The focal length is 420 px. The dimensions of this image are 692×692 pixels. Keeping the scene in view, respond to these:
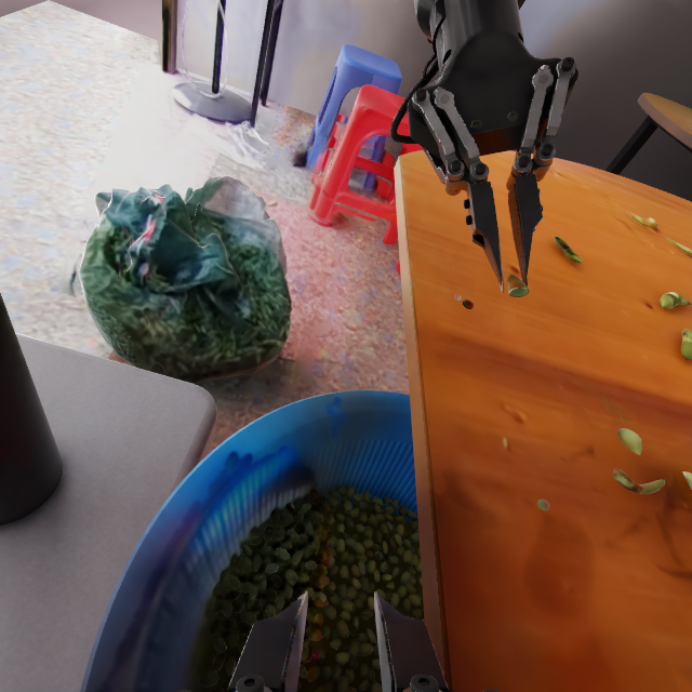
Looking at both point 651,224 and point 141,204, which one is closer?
point 651,224

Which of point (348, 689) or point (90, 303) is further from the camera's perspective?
point (90, 303)

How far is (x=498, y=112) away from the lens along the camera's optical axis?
235mm

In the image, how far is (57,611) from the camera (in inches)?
19.69

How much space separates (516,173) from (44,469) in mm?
616

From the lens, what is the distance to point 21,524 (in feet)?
1.784

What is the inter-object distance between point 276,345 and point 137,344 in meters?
0.299

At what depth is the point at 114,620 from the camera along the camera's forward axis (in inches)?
9.58

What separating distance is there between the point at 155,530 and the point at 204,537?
0.040 m

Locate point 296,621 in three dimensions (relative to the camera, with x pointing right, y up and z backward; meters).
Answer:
(-0.014, -0.076, -0.116)

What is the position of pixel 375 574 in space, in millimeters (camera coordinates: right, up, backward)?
(29, -220, -404)

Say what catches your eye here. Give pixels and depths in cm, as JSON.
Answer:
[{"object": "red stool", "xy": [378, 105], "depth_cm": 149.6}, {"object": "blue stool", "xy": [369, 65], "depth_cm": 168.9}]

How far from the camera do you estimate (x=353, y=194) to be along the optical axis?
1.613m

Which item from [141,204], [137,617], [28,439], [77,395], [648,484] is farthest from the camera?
[141,204]

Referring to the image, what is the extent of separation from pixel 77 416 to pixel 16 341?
285 mm

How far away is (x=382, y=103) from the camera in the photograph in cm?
152.3

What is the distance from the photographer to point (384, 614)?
12.1 centimetres

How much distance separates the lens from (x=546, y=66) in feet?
0.745
